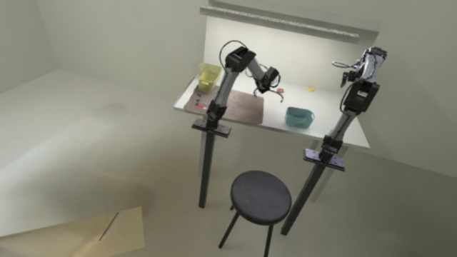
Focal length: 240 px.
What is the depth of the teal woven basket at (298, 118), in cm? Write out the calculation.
Physical span ≈ 16.1 cm
Edge pixels: (284, 115), (312, 120)
Apparent span = √((312 − 284)² + (120 − 115)²) = 28 px
Distance from the camera = focal length × physical span / apparent span = 240 × 16.1 / 28 = 138.0 cm
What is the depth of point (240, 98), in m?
1.633
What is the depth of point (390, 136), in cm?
239.2
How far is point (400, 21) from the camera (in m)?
1.837
